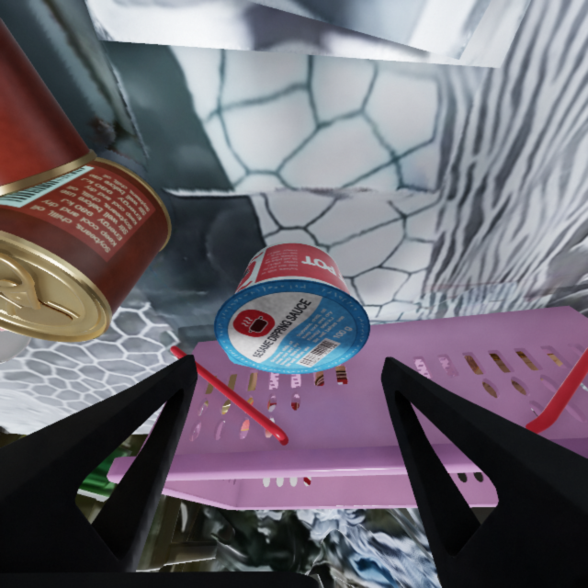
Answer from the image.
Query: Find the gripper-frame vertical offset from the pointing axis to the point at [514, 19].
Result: Up by 126 millimeters
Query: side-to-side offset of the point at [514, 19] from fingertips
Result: Right by 73 millimeters
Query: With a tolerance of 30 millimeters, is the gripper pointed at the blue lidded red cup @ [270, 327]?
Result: Yes
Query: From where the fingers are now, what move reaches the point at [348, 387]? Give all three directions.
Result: Right by 38 millimeters / down by 43 millimeters / forward by 26 millimeters
